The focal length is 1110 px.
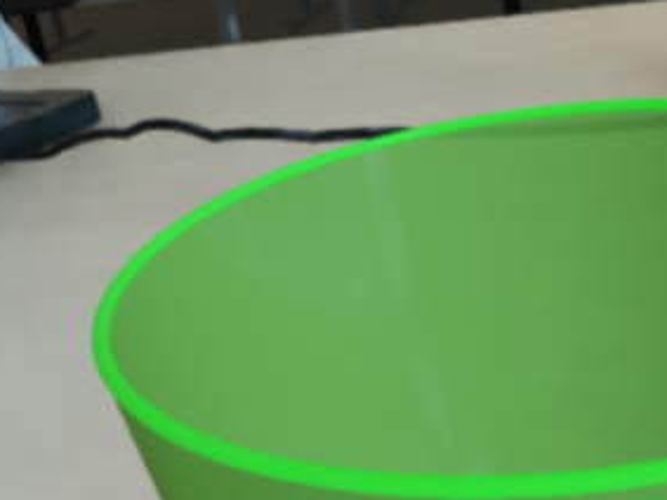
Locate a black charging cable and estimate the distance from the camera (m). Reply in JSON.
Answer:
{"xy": [156, 123], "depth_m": 0.382}

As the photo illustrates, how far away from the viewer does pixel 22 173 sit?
1.608 feet

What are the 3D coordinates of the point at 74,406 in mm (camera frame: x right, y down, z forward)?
(-63, 38, 272)

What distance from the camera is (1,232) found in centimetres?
41.5

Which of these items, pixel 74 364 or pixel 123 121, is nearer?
pixel 74 364

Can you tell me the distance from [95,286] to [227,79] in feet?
0.92

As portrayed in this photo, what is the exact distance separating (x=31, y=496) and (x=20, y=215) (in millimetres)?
212

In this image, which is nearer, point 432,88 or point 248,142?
point 248,142

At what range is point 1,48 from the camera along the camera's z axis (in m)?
1.01

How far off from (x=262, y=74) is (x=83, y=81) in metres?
0.13

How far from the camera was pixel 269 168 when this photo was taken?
43.2cm

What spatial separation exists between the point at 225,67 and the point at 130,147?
0.15m

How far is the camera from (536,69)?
1.669 ft

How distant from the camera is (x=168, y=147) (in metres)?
0.49

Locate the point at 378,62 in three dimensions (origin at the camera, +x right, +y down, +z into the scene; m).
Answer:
(0.024, -0.098, 0.581)

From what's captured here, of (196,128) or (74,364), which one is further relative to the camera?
(196,128)

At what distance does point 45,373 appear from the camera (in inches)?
11.50

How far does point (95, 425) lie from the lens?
26.0 cm
